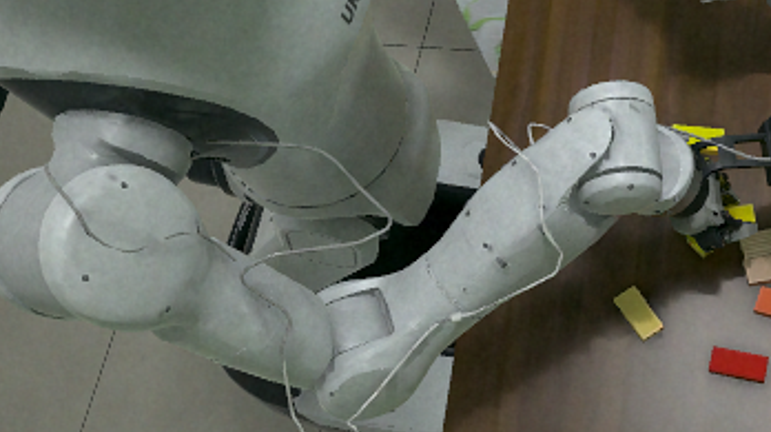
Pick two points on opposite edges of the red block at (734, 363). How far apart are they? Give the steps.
True span ≈ 5.9 cm
Edge pixels: (711, 359), (766, 370)
Span in pixels = √((766 − 711)² + (370 − 359)²) = 56 px
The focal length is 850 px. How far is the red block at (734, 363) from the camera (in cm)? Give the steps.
Depth = focal length × true span ÷ span in pixels = 850 × 5.9 ÷ 56 = 89.6 cm
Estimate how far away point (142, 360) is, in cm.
201.7
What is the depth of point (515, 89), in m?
1.122
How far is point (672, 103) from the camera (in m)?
1.061
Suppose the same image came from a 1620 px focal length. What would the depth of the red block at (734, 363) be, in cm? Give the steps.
Depth = focal length × true span ÷ span in pixels = 1620 × 5.9 ÷ 56 = 170.7 cm
